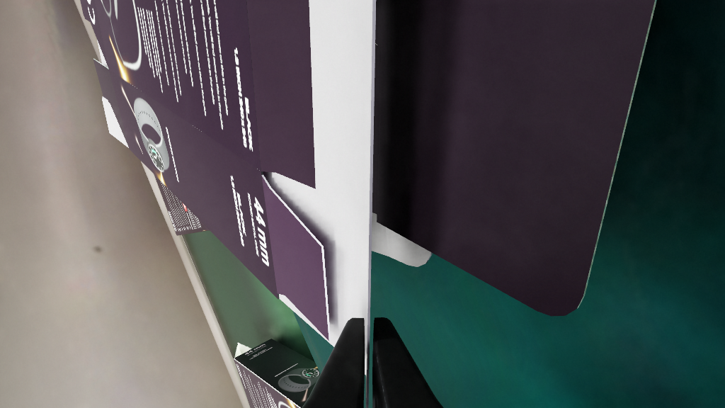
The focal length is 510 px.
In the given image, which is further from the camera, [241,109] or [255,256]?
[255,256]

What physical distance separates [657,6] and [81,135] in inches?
31.80

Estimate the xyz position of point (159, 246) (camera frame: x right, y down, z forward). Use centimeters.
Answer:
(-30.1, 6.3, 75.6)

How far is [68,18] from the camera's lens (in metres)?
0.78

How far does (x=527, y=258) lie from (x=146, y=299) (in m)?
0.75

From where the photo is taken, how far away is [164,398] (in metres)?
0.71

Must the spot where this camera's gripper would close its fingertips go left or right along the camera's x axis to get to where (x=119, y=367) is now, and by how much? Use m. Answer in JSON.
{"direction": "left", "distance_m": 0.331}

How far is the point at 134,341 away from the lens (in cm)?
70.8

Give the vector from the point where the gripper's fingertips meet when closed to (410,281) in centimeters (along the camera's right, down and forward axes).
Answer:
(1.6, -0.2, 7.0)

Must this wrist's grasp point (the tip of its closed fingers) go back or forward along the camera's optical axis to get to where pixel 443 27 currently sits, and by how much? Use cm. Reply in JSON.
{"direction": "back", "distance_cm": 3.5}

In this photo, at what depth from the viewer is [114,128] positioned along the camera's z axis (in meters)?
0.26

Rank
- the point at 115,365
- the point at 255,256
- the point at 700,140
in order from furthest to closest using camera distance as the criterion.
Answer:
the point at 115,365 → the point at 255,256 → the point at 700,140

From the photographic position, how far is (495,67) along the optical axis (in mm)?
69

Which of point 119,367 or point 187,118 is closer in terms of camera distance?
point 187,118

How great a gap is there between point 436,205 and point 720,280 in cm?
5.7

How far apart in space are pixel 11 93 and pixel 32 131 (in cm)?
6.2

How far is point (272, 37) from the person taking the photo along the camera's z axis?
0.10 meters

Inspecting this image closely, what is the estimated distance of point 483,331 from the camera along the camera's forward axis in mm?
156

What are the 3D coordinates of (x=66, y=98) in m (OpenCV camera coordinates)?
(-0.437, -0.156, 0.752)

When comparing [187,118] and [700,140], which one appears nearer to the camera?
[700,140]

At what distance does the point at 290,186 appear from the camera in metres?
0.12

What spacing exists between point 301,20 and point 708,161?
3.08 inches

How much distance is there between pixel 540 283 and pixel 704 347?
0.05m

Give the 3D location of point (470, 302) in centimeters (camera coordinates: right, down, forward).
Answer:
(3.3, 3.0, 15.7)

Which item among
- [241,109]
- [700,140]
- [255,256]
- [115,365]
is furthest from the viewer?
[115,365]

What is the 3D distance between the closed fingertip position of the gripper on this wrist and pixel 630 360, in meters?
0.06

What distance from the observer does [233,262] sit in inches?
20.11
